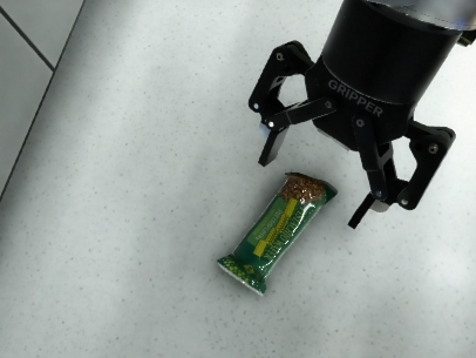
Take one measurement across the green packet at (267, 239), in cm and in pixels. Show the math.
Real size: about 12.7 cm
Endpoints: (238, 280), (313, 178)
Apparent size = sqrt((313 - 238)^2 + (280 - 178)^2) = 127 px
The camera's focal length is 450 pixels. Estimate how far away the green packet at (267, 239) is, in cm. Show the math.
Distance from the camera = focal length * real size / apparent size = 450 * 12.7 / 127 = 45.0 cm
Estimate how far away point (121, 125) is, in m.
0.51
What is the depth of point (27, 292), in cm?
45.9
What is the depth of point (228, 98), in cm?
50.5
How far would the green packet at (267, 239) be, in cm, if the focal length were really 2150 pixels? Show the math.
Distance from the camera = focal length * real size / apparent size = 2150 * 12.7 / 127 = 215.0 cm
